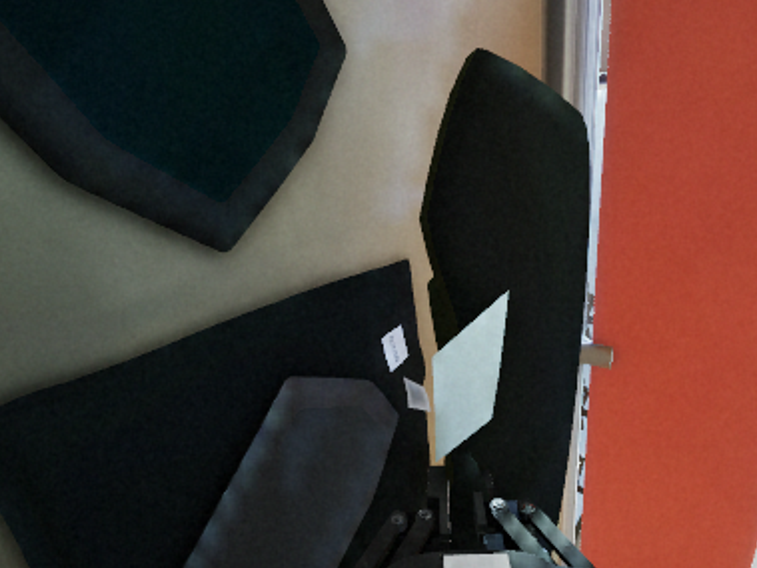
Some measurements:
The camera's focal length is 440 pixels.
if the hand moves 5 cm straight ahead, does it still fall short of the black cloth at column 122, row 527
no

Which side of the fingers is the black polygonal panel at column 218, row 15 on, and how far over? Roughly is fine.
left 0.13 m

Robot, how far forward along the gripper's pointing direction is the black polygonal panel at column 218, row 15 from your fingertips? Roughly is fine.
0.12 m

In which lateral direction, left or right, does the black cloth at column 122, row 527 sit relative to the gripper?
left

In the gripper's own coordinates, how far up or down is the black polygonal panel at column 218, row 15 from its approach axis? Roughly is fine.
up 0.21 m

